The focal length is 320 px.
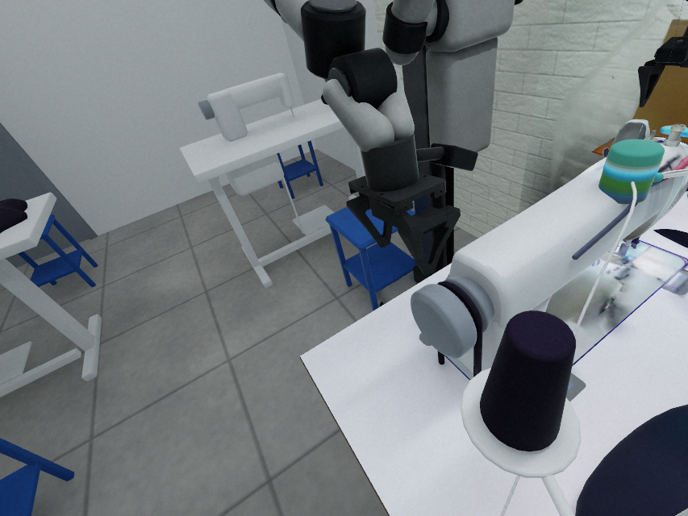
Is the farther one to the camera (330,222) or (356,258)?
(356,258)

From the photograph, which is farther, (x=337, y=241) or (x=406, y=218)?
(x=337, y=241)

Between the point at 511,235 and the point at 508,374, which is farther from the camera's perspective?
the point at 511,235

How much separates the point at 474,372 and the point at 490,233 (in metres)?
0.184

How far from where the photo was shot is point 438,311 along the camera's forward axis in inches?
13.84

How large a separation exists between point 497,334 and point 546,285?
0.083m

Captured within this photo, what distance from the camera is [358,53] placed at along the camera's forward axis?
0.307 m

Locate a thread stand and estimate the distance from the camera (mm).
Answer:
(559, 455), 231 mm

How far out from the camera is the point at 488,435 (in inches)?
9.91

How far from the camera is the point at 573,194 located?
423mm

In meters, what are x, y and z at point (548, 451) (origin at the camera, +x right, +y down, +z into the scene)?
(0.155, 0.145, 0.234)

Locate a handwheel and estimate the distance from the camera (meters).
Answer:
[448, 338], 0.355 meters

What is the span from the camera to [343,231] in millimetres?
1398

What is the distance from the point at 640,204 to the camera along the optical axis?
41.6 cm

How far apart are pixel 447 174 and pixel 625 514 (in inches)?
37.48

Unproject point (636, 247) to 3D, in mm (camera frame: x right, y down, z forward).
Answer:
(581, -21, 603)

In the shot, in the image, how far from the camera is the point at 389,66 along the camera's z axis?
0.307 meters

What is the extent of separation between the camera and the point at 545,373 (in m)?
0.184

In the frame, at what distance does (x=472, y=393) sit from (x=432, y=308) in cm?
10.1
